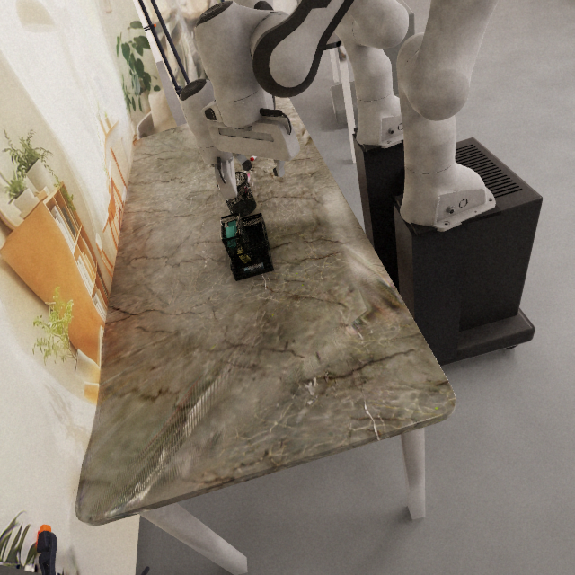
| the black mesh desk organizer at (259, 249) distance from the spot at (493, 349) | 953 mm |
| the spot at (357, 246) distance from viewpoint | 1042 mm |
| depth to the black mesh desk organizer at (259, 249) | 1061 mm |
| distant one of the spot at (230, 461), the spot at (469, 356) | the spot at (469, 356) |
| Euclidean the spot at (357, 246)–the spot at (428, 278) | 245 mm |
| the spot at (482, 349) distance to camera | 1470 mm |
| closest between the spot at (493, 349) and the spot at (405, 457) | the spot at (405, 457) |
